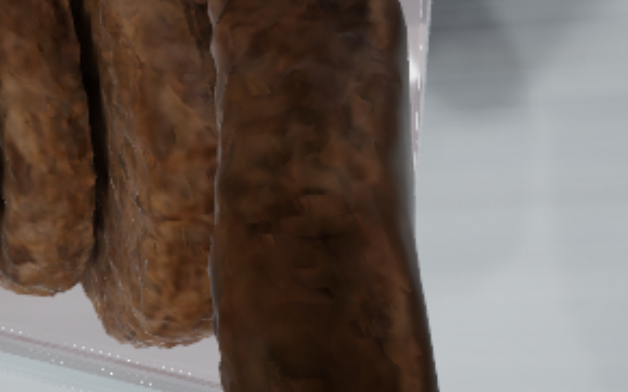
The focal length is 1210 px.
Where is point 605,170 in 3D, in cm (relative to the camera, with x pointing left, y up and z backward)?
(-5.2, 0.5, -21.8)

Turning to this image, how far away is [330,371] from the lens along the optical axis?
79 millimetres

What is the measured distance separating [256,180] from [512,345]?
0.170m

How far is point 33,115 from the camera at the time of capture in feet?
0.555

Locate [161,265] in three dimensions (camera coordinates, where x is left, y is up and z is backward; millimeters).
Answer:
(21, -10, -167)

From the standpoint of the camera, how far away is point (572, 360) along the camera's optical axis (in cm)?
24.1

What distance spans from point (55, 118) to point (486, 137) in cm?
8.6

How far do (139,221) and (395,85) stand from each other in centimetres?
8.8

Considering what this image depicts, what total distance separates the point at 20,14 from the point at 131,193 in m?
0.029

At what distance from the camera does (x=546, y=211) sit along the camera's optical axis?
8.89 inches

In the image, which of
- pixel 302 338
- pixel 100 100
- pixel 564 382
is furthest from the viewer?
pixel 564 382

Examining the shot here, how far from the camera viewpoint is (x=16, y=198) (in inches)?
6.95

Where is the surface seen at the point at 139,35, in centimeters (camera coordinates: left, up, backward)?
(2.2, 2.1, -15.4)

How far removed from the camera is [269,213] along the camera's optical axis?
8.2 centimetres

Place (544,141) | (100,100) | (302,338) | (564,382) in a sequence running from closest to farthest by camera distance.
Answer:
(302,338) → (100,100) → (544,141) → (564,382)

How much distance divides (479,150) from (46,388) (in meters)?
0.132

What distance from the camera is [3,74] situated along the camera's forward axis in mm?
167

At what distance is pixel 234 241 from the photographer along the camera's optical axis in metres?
0.082

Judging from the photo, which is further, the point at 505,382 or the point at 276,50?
the point at 505,382

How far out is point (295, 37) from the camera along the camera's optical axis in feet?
0.297

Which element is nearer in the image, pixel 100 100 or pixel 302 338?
pixel 302 338

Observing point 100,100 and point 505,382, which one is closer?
point 100,100
